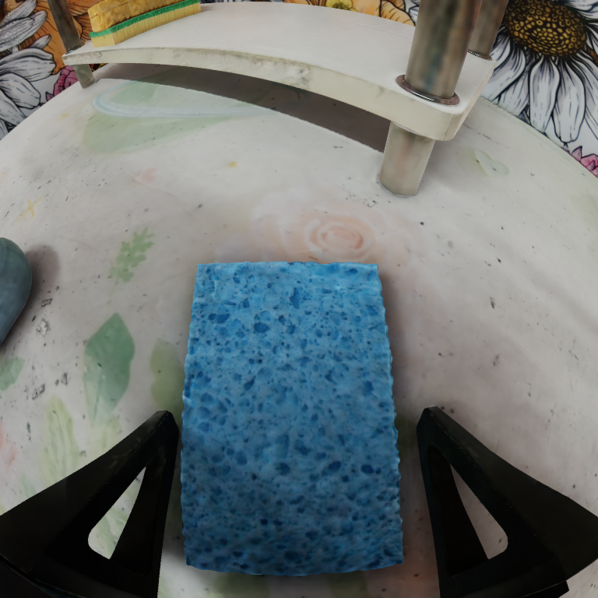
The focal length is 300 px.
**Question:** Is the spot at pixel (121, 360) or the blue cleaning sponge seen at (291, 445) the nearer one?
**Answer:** the blue cleaning sponge seen at (291, 445)

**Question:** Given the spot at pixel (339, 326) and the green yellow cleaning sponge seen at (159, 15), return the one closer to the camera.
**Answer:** the spot at pixel (339, 326)

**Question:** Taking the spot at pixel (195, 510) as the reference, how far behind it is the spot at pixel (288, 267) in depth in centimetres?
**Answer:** approximately 4.0 cm

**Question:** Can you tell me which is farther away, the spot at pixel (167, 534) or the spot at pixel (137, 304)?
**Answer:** the spot at pixel (137, 304)

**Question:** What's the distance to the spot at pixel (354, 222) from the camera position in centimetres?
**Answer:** approximately 15.2 cm

